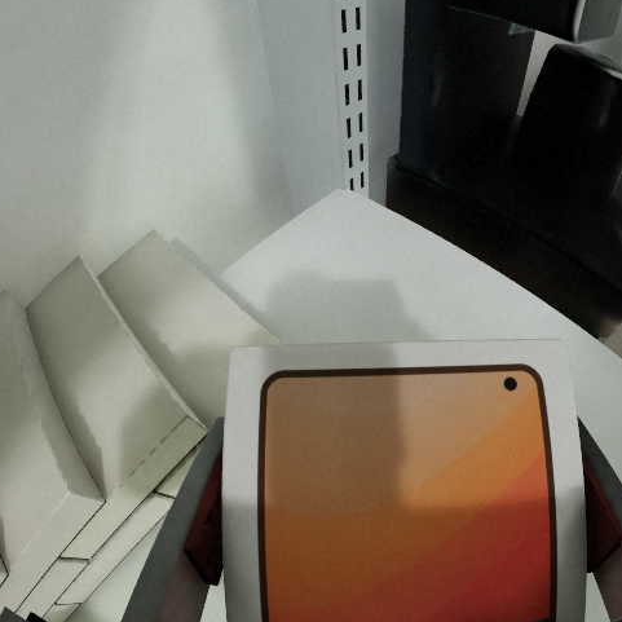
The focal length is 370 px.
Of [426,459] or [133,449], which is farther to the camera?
[133,449]

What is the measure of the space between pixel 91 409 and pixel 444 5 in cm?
40.6

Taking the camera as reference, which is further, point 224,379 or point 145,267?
point 145,267

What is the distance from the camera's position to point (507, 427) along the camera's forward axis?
0.220 feet

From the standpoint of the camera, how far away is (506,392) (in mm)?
71

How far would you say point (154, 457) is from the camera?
0.494 feet

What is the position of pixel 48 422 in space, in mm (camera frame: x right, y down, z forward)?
(-132, 48, 144)

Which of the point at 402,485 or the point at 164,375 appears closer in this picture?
the point at 402,485

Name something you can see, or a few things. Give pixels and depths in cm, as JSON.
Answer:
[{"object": "black coffee machine", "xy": [445, 110], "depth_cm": 34.3}]

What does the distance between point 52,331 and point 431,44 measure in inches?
15.52

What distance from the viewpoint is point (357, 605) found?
0.06 metres

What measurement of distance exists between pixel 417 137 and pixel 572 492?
404mm

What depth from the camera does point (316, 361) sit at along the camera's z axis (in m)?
0.08

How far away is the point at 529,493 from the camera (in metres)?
0.06

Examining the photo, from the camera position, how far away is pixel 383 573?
58mm

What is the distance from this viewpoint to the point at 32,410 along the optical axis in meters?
0.14

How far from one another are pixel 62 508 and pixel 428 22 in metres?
0.44

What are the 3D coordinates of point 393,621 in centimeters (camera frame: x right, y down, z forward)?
(1.4, 6.2, 5.3)
